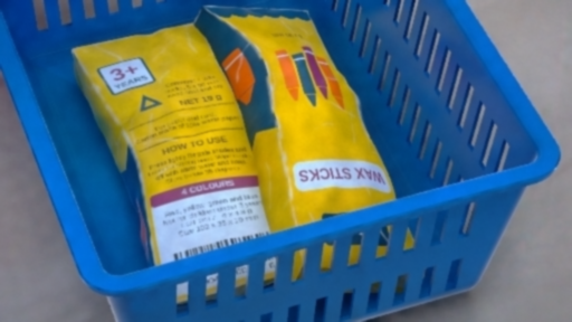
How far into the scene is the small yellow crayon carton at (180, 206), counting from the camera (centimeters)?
48.8 cm
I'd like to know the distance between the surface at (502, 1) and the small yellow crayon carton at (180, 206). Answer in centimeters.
13.4 cm
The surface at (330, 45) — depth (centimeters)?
55.0 cm
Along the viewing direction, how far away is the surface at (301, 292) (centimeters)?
45.2 cm
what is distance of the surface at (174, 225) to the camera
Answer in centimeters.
48.4 cm
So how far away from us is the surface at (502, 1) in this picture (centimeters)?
56.6 cm
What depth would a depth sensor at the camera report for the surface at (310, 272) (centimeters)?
44.6 cm
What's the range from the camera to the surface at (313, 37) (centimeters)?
53.2 cm
